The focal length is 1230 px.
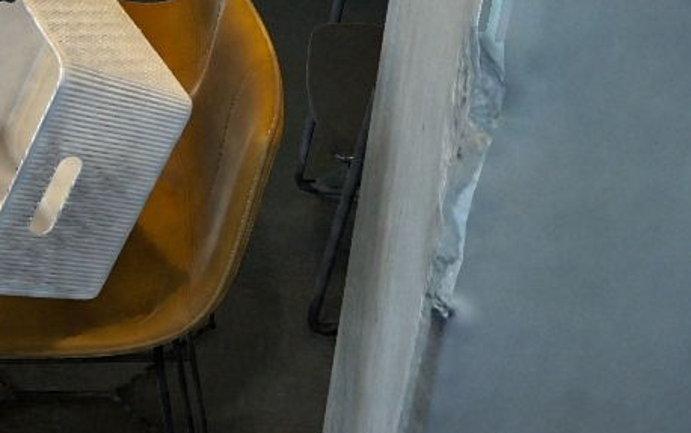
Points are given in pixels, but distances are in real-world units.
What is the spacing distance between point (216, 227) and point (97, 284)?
15.1 centimetres

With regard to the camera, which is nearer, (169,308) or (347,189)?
(169,308)

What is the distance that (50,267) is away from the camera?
1361 millimetres

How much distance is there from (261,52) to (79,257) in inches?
12.66

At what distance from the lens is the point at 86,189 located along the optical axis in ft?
4.339

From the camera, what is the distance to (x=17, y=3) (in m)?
1.566

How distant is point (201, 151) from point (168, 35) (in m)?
0.440

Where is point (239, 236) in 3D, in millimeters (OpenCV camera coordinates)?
(-118, 21, 1379)

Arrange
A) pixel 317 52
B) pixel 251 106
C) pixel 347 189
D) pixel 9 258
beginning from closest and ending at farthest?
pixel 9 258
pixel 251 106
pixel 347 189
pixel 317 52

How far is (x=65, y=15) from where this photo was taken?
4.408ft

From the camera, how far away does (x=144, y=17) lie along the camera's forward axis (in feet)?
6.752

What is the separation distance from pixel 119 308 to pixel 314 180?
1.522m

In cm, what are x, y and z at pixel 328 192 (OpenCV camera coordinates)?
(-4.3, -5.9, 295.1)

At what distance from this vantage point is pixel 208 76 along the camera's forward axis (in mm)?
1629

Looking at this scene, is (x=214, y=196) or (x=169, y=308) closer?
(x=169, y=308)

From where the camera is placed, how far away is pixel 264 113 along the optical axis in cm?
136.7

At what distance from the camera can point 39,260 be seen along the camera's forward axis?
1347mm
